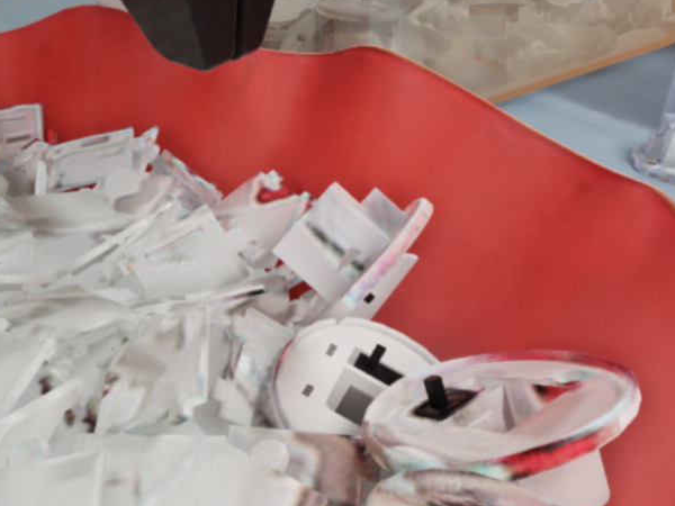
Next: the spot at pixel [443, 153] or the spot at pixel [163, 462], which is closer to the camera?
the spot at pixel [163, 462]
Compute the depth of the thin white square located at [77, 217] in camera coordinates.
132 mm
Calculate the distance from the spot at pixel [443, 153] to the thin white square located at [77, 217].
73 mm
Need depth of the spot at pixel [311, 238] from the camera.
118 mm
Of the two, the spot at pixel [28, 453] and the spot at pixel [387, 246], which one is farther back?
the spot at pixel [387, 246]
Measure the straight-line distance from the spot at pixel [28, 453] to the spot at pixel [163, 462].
15 mm
